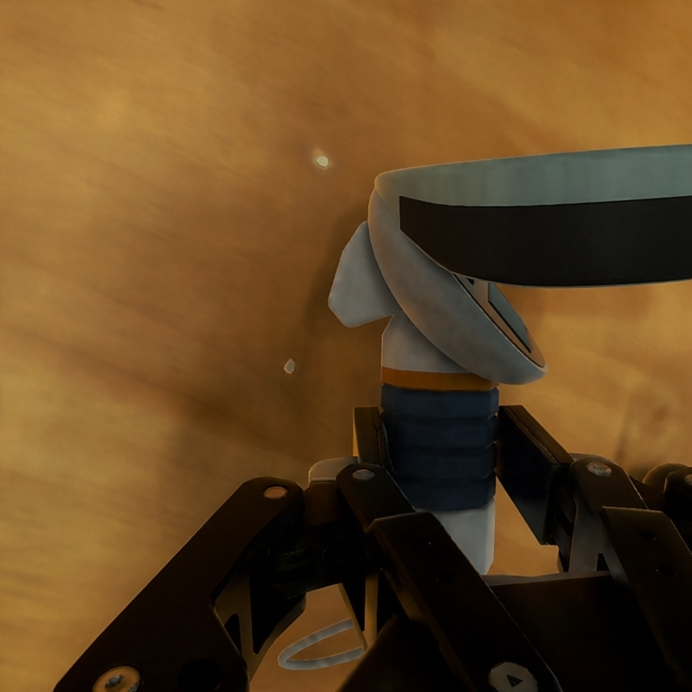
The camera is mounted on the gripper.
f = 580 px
Would you say point (436, 553) lies more than 14 cm from where the camera is? Return a boolean.

false

Depth estimate for point (644, 232), please. Answer in a sentence.

Relative to the camera, point (644, 232) sits at a depth of 10.5 cm.

What's the camera's distance to point (103, 34)? Answer in a sentence.

Point (103, 34) has a depth from the camera of 17.7 cm.

checking depth order, point (638, 688) or point (21, 61) nearer the camera? Answer in a sentence.

Comparing how far point (638, 688) and point (21, 61) are from the camera, the nearer is point (638, 688).

From this vantage point, how far off is point (685, 138)? Answer in a sentence.

Along the camera's viewing axis, point (685, 138) is 26.0 cm out.

